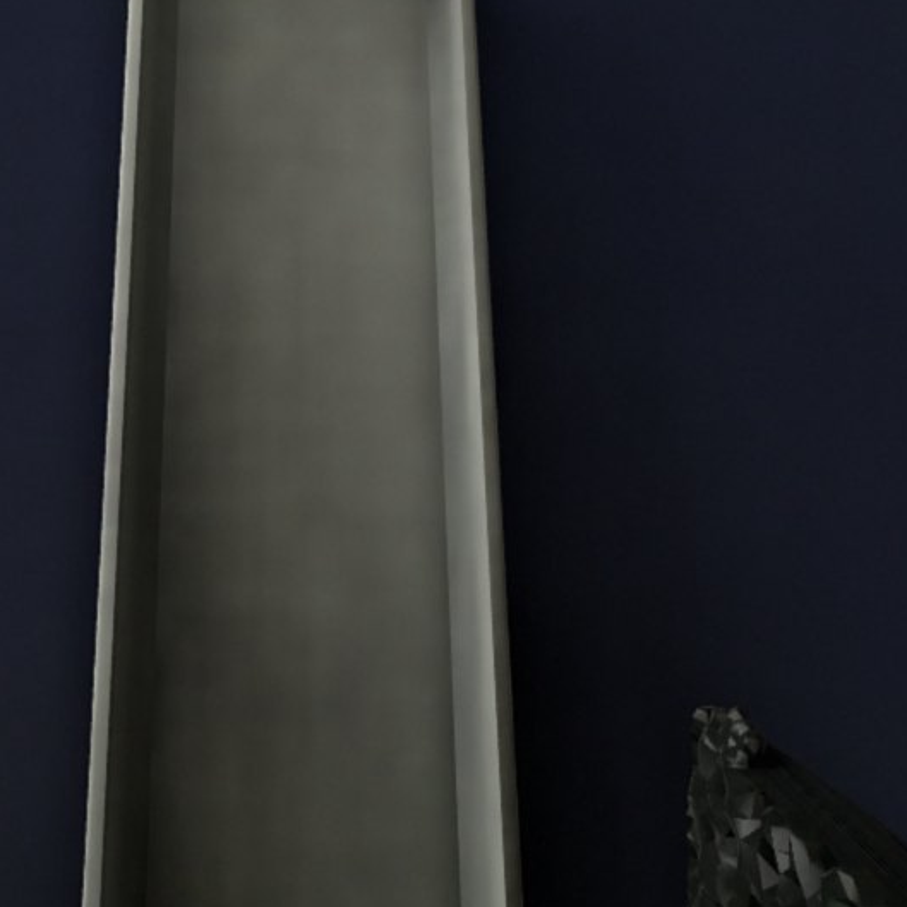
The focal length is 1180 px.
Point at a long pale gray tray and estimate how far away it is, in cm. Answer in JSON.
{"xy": [319, 254], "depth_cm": 15.1}
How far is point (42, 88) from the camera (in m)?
0.161
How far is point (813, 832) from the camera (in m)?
0.074
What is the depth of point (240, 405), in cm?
14.5
